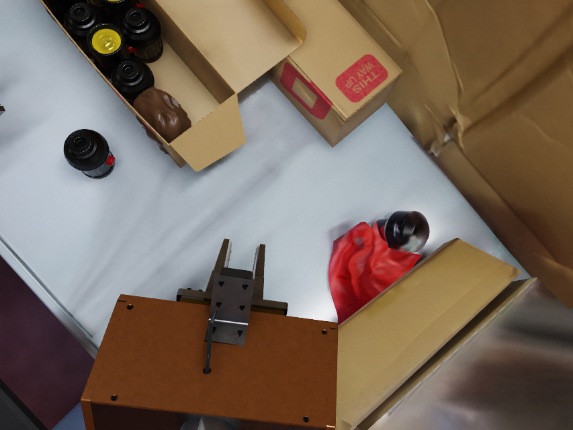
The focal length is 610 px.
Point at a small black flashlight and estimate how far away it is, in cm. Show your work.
Position in the image: (87, 156)
Opposite edges: (75, 168), (105, 139)
Size in the image = √((105 − 75)² + (168 − 139)²) = 42 px
Real size ≈ 3.8 cm
Depth = focal length × real size ÷ size in the image = 610 × 3.8 ÷ 42 = 55.2 cm
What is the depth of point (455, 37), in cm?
53.6
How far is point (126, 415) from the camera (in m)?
0.37
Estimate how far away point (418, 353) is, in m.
0.48
